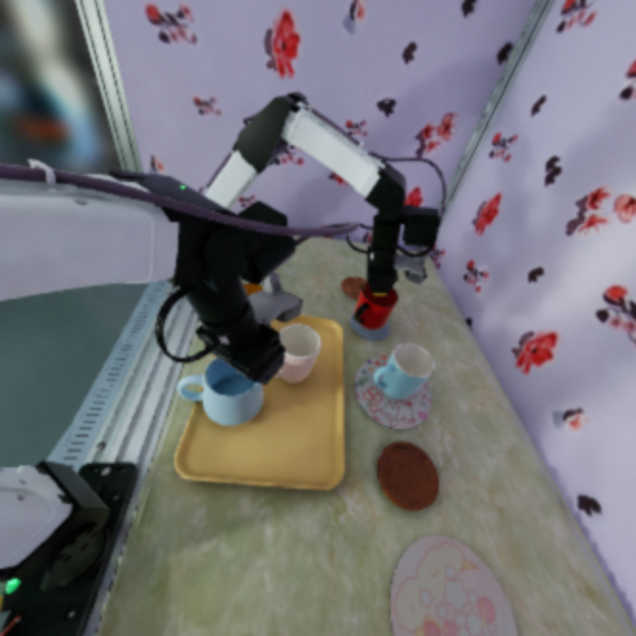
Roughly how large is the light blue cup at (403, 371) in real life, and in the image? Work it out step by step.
Actual span ~ 11.4 cm
Opposite edges: (385, 390), (425, 350)
Span in the image = sqrt((425 - 385)**2 + (390 - 350)**2) = 57 px
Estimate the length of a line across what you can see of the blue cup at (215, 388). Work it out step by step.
Actual span ~ 12.3 cm
Opposite edges: (192, 375), (256, 413)
Span in the image = sqrt((256 - 192)**2 + (413 - 375)**2) = 74 px
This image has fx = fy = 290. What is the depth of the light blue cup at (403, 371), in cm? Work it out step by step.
Distance = focal length * actual span / span in the image = 290 * 11.4 / 57 = 58.0 cm
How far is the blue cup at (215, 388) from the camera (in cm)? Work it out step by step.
Distance = focal length * actual span / span in the image = 290 * 12.3 / 74 = 48.2 cm
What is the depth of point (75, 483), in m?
0.290
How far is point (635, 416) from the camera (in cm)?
46.5
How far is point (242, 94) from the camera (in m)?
0.787
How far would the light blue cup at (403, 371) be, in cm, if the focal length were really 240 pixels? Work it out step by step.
Distance = focal length * actual span / span in the image = 240 * 11.4 / 57 = 48.0 cm
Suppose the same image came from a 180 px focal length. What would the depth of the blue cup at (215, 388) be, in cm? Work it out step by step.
Distance = focal length * actual span / span in the image = 180 * 12.3 / 74 = 29.9 cm
